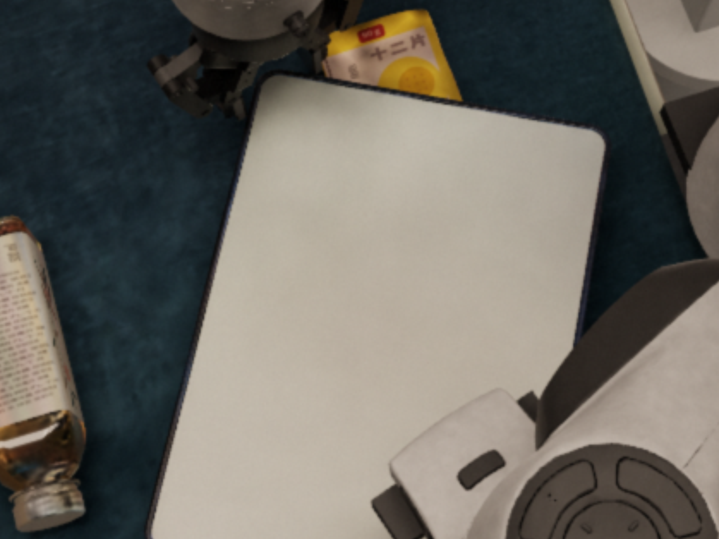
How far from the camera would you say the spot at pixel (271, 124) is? 86.2 cm
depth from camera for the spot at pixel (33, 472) 79.3 cm
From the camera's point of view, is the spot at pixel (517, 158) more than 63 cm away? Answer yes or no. yes
